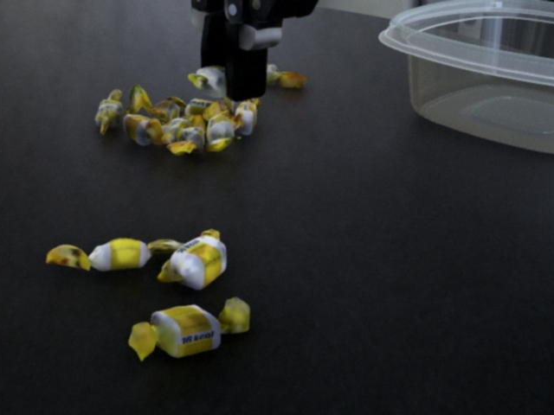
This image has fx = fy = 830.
The estimated depth of the wrapped candy near <212, 87> from the camera is 39.4 centimeters.
Weighing the surface at <521, 267> against the surface at <132, 367> for camera distance, the nearer is the surface at <132, 367>.
The direct distance between the wrapped candy near <212, 87> and the surface at <132, 367> works out to 15.6 centimeters.
